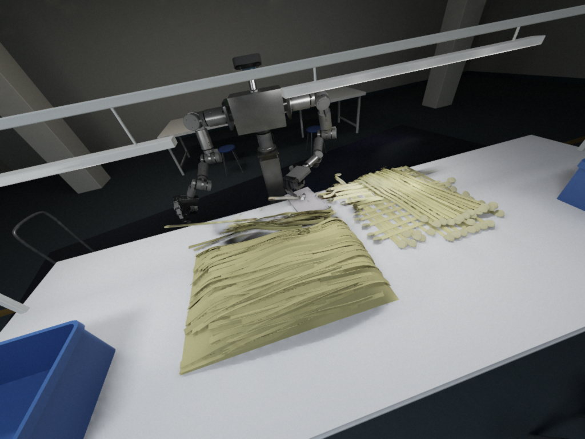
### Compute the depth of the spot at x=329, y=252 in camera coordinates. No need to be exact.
34 inches.

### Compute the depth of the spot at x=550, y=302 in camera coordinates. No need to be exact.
31 inches.

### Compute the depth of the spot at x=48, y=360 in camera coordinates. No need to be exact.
32 inches.

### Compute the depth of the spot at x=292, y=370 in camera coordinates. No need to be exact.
29 inches.

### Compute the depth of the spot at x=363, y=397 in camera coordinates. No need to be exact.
26 inches.

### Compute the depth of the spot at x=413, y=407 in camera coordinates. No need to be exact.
46 inches.

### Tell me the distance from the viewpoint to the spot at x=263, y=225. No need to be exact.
51 inches.

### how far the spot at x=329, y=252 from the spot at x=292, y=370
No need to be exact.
18 inches.

